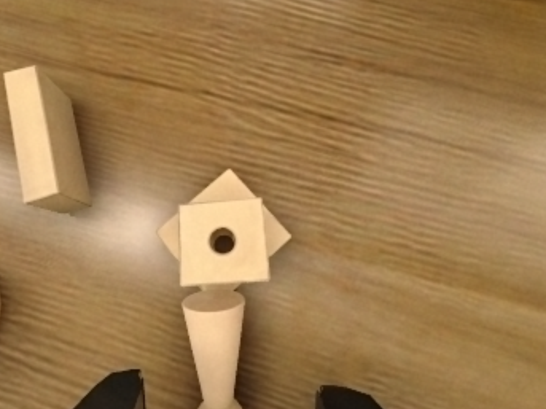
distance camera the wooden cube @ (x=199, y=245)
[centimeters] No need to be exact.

10

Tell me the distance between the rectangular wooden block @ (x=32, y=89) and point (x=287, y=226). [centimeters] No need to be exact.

13

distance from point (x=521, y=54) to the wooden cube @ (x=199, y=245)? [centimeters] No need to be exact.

20

